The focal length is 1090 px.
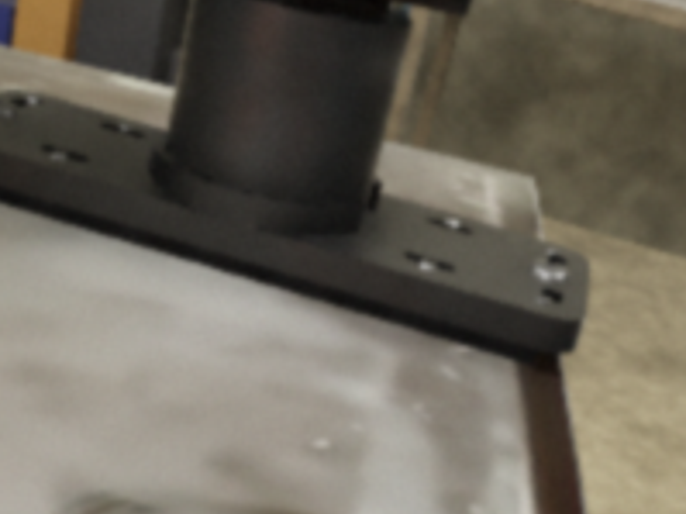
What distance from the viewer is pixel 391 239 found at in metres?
0.315

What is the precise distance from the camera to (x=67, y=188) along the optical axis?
30.6 centimetres

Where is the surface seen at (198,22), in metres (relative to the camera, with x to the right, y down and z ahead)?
(-0.039, -0.063, 0.298)

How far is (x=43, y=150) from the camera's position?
1.044 ft

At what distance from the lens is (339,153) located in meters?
0.301

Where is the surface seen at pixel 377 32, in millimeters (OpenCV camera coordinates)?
(9, -59, 292)

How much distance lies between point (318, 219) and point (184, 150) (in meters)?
0.042

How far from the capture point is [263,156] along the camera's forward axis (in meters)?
0.295

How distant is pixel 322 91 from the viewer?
29.1 cm

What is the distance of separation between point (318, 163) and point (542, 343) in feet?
0.253

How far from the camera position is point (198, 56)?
0.298 m

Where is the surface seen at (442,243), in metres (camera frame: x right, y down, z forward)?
(0.030, -0.004, 0.323)

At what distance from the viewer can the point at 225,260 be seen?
30.6 centimetres

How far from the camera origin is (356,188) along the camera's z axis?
31.2 centimetres
